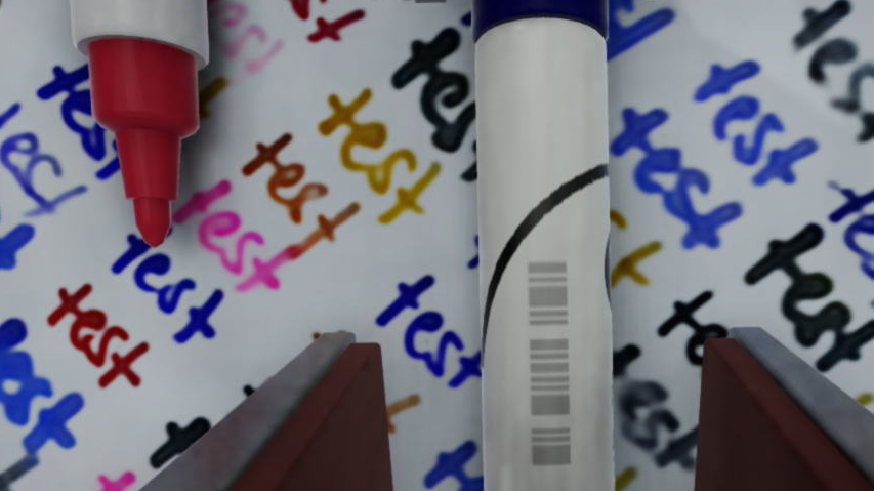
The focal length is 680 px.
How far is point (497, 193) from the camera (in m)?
0.077
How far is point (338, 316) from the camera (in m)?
0.107
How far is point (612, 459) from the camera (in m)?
0.081
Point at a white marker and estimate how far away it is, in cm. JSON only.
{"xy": [554, 57], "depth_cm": 7.5}
